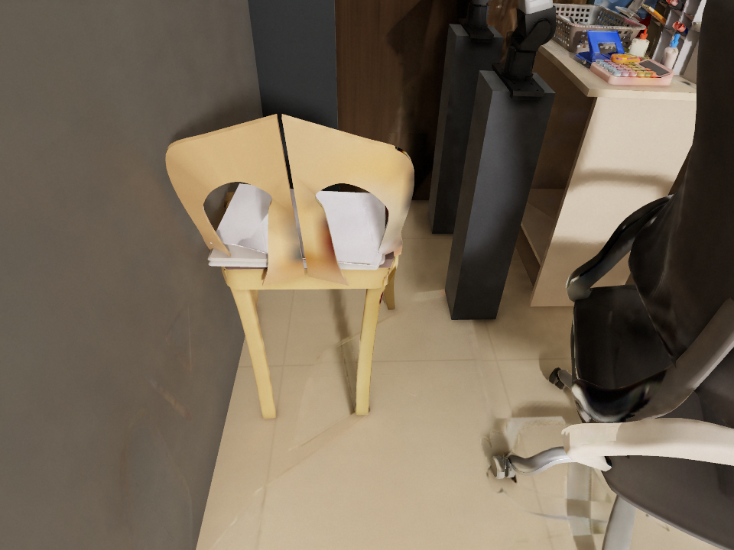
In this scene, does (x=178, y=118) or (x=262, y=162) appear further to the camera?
(x=178, y=118)

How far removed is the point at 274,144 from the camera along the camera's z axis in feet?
2.189

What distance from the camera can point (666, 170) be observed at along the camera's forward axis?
118.4cm

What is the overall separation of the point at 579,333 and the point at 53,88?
83.3cm

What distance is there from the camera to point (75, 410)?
0.559 m

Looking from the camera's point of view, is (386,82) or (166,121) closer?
(166,121)

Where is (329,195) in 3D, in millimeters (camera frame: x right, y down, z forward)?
(-80, -177, 1068)

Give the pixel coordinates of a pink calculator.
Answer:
[644,76]

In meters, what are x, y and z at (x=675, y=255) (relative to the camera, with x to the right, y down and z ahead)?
(0.458, -0.029, 0.668)

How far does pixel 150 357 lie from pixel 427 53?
133.3 cm

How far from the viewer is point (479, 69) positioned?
1.406 m

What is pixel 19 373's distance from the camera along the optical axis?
1.543 feet

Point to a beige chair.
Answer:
(372, 165)

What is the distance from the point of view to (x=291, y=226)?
32.61 inches

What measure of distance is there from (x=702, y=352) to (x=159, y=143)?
0.846m

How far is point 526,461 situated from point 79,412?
0.855 meters

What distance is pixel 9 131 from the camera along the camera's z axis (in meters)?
0.459

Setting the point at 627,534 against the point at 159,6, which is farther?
the point at 627,534

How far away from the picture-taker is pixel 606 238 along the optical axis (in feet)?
4.341
